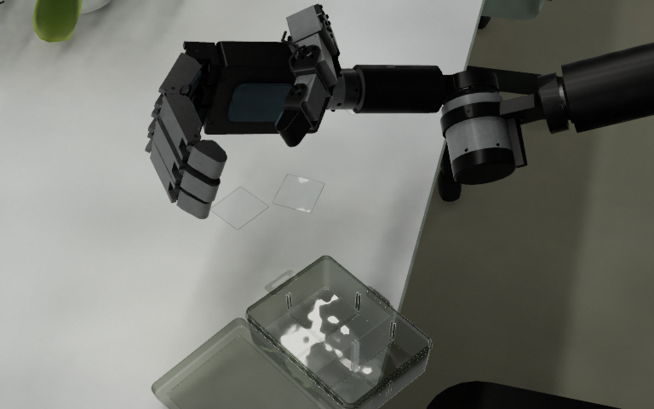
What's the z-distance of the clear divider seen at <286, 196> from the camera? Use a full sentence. Looking through the camera, the clear divider seen at <286, 196> is about 1.46 m away.
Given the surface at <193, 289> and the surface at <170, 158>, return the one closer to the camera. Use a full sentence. Looking at the surface at <193, 289> and the surface at <170, 158>, what sits nearer the lens is the surface at <170, 158>.
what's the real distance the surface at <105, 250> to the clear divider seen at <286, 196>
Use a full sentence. distance from the surface at <105, 250> to the clear divider seen at <286, 196> is roughly 0.22 m
